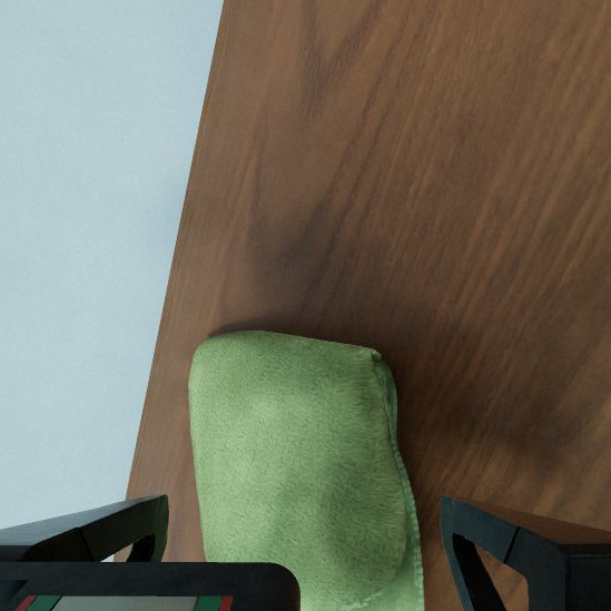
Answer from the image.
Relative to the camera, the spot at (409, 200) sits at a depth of 223 millimeters.
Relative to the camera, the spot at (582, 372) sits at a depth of 179 millimeters.
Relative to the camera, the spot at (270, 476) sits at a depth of 243 millimeters.
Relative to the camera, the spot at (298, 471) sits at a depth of 231 millimeters.
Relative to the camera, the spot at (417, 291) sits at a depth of 223 millimeters.
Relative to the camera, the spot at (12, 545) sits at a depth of 96 millimeters.
